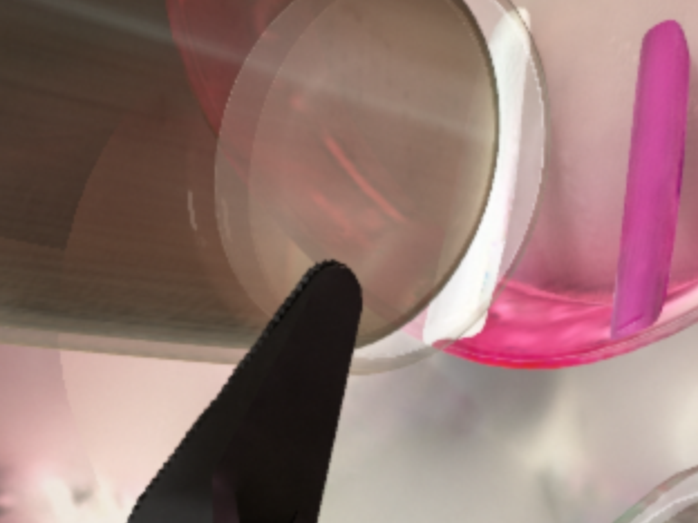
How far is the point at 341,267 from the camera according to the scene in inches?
25.21

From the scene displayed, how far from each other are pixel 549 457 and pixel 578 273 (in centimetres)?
8.3

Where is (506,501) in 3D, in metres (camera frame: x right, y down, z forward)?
(0.026, 0.040, 0.941)

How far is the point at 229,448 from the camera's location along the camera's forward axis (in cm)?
62.8

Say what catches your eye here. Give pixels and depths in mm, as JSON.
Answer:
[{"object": "purple utensil", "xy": [663, 137], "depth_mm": 840}]

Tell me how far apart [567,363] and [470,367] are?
0.123 meters

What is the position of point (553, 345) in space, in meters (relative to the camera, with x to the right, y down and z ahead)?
(0.030, 0.012, 0.835)

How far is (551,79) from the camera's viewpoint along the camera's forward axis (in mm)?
870

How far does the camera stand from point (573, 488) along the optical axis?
0.931m

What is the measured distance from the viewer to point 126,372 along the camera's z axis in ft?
3.332

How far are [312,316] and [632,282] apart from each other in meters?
0.194

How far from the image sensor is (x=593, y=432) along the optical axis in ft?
3.049

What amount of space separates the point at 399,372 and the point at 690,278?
0.132 meters

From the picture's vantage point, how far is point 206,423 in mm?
632

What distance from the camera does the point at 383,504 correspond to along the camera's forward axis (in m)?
0.962
